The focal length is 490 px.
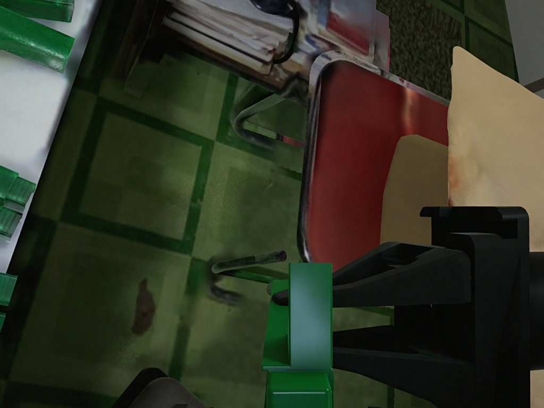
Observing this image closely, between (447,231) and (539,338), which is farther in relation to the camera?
(447,231)

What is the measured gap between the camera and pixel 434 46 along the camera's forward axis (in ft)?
4.29

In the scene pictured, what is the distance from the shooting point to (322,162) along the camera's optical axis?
0.77 m

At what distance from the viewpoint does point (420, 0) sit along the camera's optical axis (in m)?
1.33

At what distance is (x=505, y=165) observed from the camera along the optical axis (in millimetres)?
544

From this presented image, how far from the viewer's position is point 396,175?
31.24 inches

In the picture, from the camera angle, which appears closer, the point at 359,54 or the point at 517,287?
the point at 517,287

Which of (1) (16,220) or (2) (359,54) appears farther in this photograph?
(2) (359,54)

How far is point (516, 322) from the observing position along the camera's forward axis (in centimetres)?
20.4

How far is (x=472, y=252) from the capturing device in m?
0.20

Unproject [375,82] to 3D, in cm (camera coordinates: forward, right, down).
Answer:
(88.3, 18.5, -21.8)

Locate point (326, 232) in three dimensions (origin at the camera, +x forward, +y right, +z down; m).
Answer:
(0.741, 0.083, 0.043)

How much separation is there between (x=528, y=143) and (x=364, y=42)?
48.8 cm

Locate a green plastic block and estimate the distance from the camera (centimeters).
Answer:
(300, 347), 13.0 centimeters

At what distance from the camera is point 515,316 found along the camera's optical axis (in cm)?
20.4

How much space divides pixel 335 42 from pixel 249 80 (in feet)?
0.61

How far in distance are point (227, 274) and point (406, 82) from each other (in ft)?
1.83

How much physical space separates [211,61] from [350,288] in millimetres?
838
